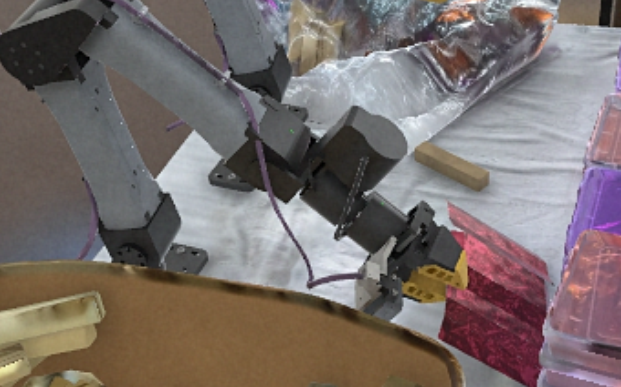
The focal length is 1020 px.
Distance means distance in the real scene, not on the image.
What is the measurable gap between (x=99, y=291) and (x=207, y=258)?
0.922 ft

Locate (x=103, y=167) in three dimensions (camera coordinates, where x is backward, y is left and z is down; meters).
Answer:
(-1.131, 0.219, -0.028)

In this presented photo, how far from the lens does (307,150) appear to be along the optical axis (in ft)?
3.654

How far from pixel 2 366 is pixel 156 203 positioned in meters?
0.249

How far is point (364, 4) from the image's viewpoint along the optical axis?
164.6cm

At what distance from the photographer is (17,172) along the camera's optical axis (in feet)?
8.945

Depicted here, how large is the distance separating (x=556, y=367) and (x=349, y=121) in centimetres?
31.8

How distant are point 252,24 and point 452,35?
1.136ft

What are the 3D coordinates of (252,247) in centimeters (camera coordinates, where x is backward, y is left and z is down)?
(-135.4, 7.3, 7.0)

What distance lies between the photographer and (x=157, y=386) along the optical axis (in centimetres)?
110.2

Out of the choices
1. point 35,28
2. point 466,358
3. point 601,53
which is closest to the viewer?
point 35,28

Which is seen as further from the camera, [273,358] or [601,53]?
[601,53]

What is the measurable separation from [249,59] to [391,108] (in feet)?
0.771

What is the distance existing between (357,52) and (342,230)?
0.601 metres

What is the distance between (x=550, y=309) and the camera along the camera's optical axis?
99.1 cm

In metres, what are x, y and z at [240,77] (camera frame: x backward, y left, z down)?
(-1.393, 0.092, -0.155)

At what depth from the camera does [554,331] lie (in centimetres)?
96.7

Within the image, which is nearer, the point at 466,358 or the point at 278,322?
the point at 278,322

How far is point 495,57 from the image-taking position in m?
1.572

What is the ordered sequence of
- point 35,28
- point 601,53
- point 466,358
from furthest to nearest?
point 601,53 → point 466,358 → point 35,28

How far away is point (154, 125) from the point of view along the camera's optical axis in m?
2.846

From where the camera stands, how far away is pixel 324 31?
1.651 meters
